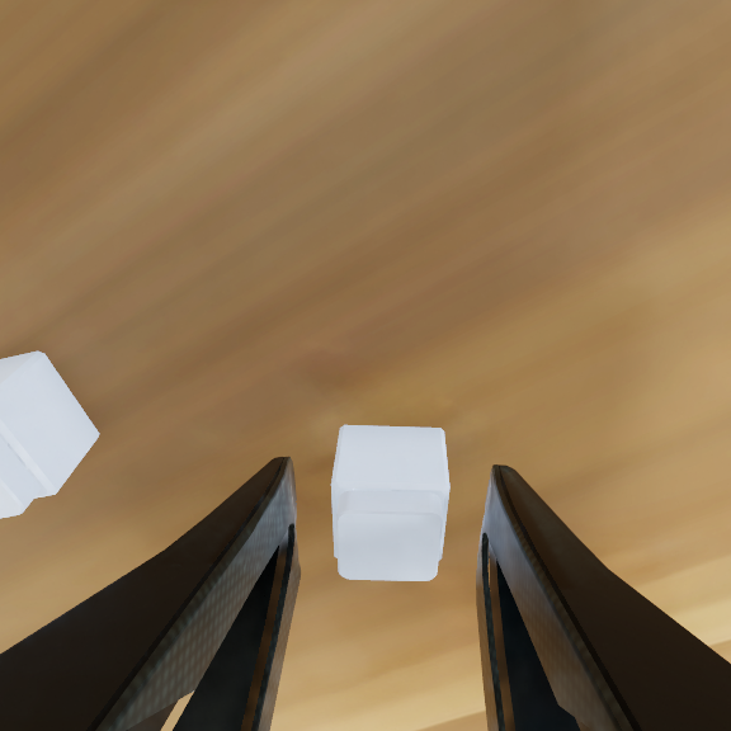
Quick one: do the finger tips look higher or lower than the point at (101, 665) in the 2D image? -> higher
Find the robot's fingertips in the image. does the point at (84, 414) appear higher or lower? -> higher
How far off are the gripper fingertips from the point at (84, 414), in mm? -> 58
